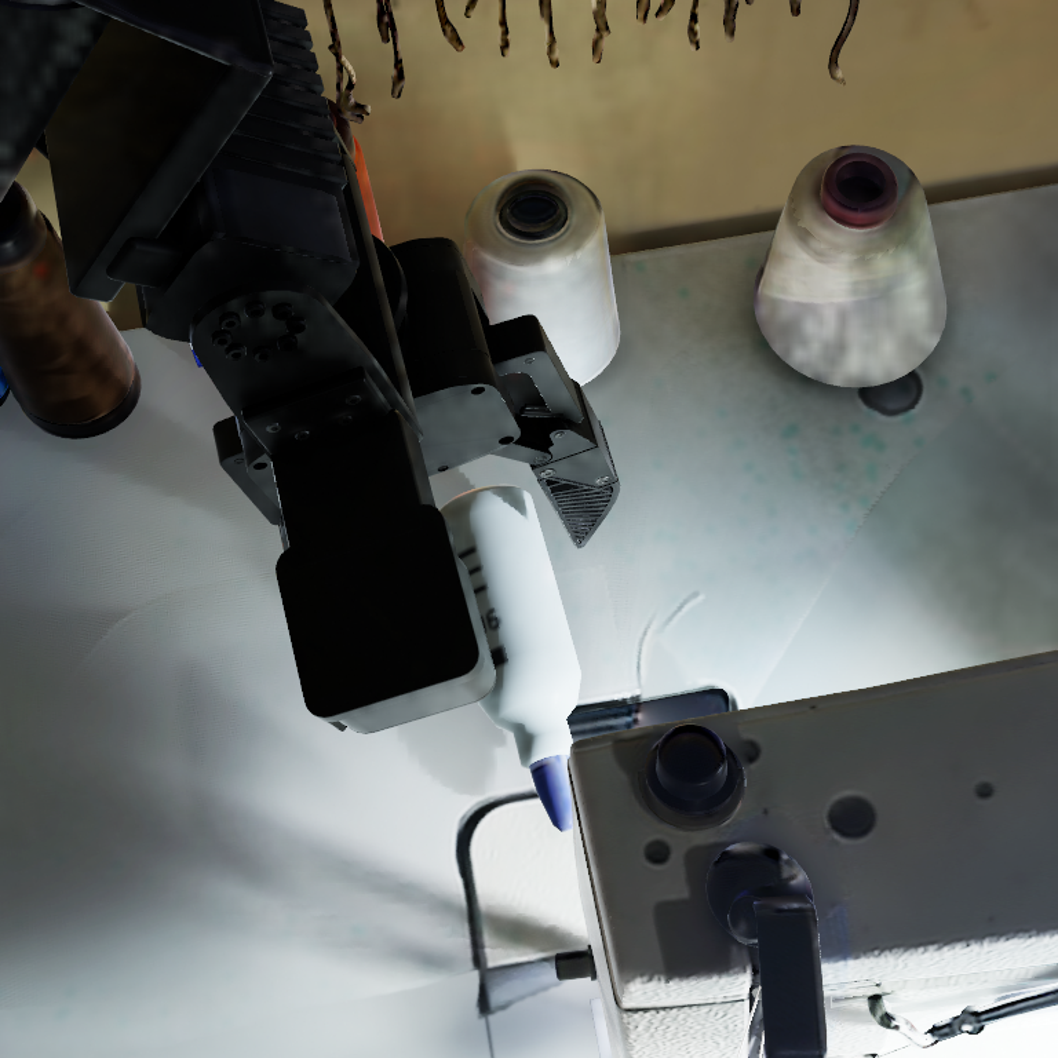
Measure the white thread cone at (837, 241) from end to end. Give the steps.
True span ≈ 9.7 cm
Endpoints: (820, 154), (867, 387)
Span in the image = sqrt((867 - 820)^2 + (387 - 154)^2) = 238 px
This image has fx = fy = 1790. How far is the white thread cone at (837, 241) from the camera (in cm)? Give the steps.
Depth = focal length * true span / span in the image = 1790 * 9.7 / 238 = 73.0 cm
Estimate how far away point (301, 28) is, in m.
0.469
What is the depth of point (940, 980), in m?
0.425
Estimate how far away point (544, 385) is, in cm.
56.9
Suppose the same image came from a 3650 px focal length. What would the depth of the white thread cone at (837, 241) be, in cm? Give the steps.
Depth = focal length * true span / span in the image = 3650 * 9.7 / 238 = 148.8 cm
